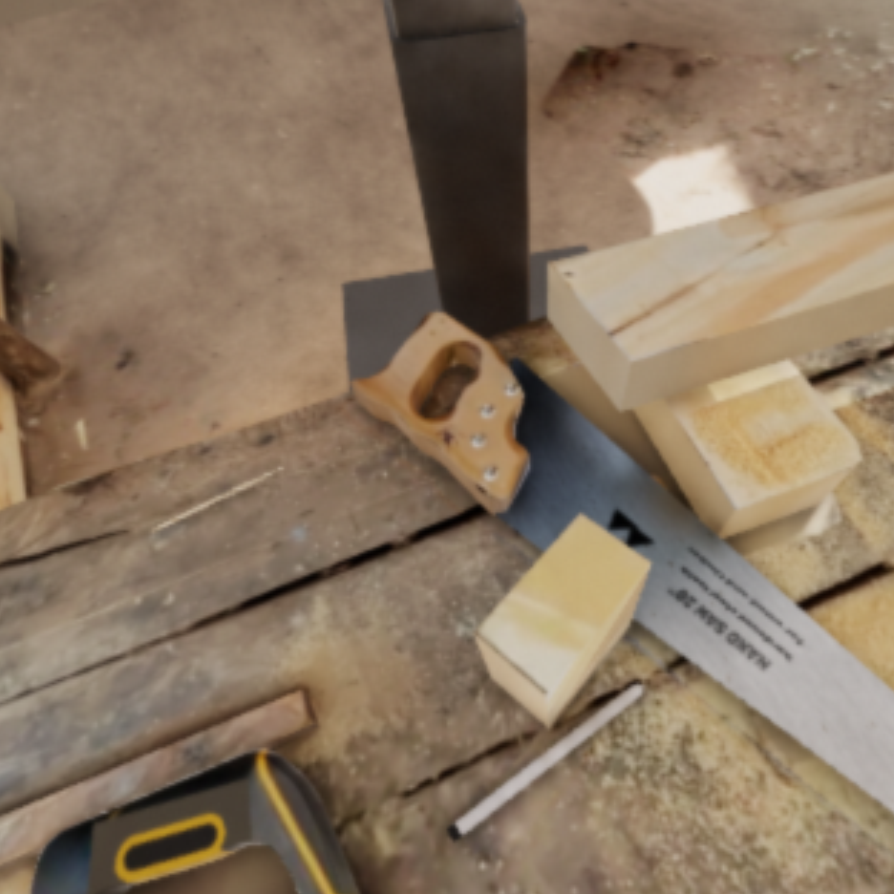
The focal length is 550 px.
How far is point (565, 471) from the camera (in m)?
0.391
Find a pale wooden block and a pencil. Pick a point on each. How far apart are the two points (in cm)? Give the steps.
Pale wooden block: pixel (786, 434), depth ≈ 35.7 cm
Pencil: pixel (457, 826), depth ≈ 29.5 cm
Difference in the image plane ≈ 30.3 cm
Depth difference = 35.7 - 29.5 = 6.2 cm
Distance = √(difference in the image plane² + depth difference²) = √(30.3² + 6.2²) = 30.9 cm
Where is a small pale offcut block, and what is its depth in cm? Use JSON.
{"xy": [568, 631], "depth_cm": 25.0}
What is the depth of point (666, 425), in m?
0.383
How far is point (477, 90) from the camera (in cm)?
59.2
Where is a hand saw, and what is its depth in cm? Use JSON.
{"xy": [832, 712], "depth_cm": 30.6}
